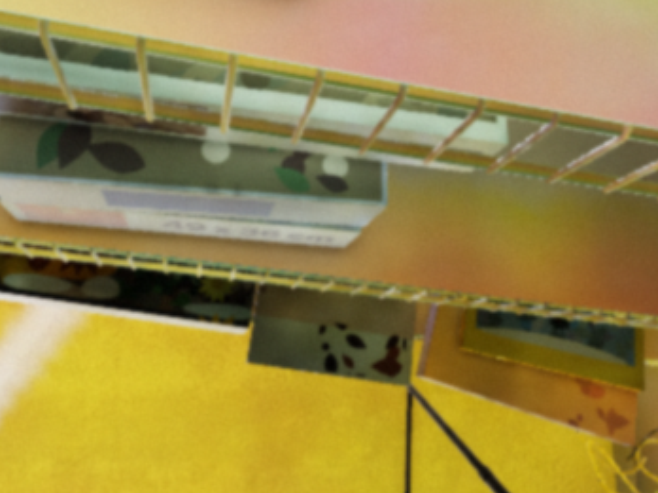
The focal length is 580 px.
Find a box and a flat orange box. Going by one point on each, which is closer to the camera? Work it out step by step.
Box: at (303, 182), depth ~ 35.0 cm
Flat orange box: at (524, 388), depth ~ 72.2 cm
Depths: 35.0 < 72.2
Answer: box
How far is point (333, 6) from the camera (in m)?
0.174
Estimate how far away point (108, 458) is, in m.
1.192
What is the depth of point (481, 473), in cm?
89.3
